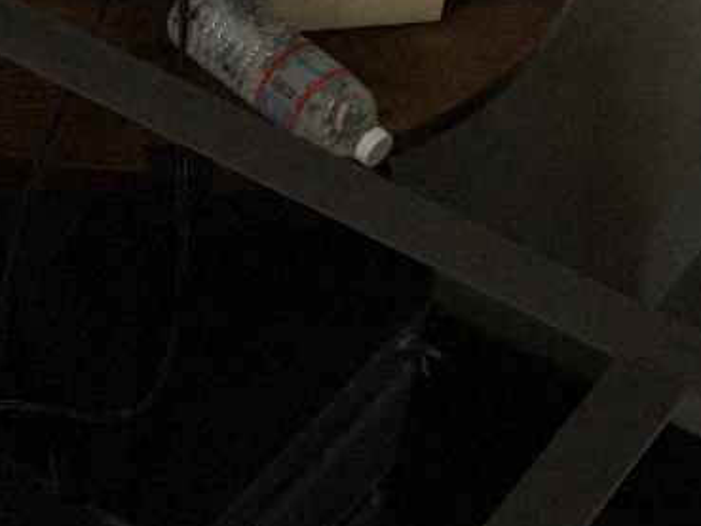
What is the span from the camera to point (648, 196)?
17.346ft

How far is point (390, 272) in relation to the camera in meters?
4.797

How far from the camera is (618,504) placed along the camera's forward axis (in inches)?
216.20

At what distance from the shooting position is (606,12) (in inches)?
204.24

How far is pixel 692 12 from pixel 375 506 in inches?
20.63

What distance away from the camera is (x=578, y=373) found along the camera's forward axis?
545.4 cm

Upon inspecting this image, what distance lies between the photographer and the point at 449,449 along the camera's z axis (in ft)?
18.075

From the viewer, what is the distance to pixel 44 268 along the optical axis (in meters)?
4.719

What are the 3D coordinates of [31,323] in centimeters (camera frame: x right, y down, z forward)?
(-25.2, 4.8, 467.2)

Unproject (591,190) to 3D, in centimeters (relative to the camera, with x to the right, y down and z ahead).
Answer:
(21.7, -6.5, 531.7)

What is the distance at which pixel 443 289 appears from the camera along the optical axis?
547.8cm

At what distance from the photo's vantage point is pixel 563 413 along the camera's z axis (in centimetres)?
548.5

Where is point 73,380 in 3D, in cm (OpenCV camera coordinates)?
(-21.1, 9.0, 450.9)
